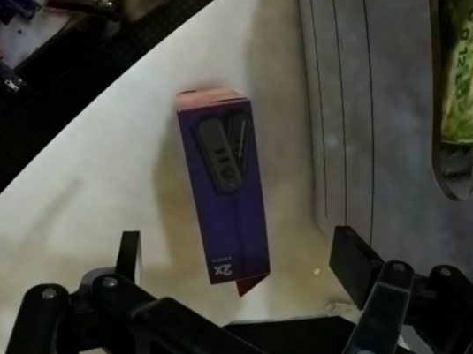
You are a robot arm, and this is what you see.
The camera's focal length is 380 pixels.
- Estimate the straight-line distance from the gripper tips to point (42, 49).
- Approx. 443 mm.
- Please state the horizontal and vertical adjustment that aligns the gripper's axis with point (402, 247).
- 106 mm to the right, 18 mm down.
- how far forward along the gripper's axis is point (402, 247) relative to the finger tips
- Approx. 12 mm.
- Could you work out the full three-part move from my fingertips to point (400, 244)?
- 106 mm to the right, 17 mm down, 14 mm forward.
